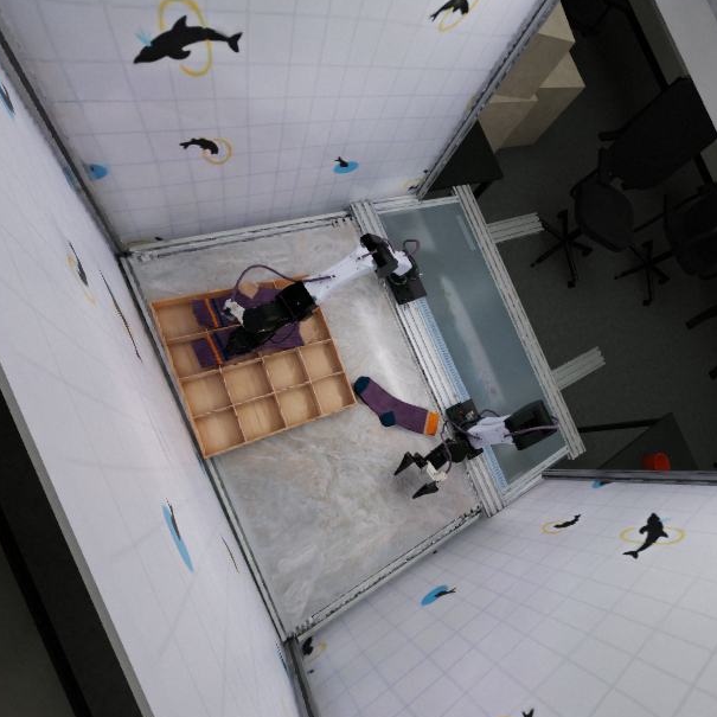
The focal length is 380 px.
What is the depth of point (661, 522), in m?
0.903
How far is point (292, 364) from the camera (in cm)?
116.8
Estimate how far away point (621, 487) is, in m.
1.150
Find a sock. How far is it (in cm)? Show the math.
Pixel: (370, 390)
Endpoints: (356, 391), (435, 432)
Size in pixels = √((435 − 356)² + (432 − 391)²) = 89 px
Real size ≈ 30.8 cm
Depth = focal length × real size ÷ size in pixels = 380 × 30.8 ÷ 89 = 131.5 cm
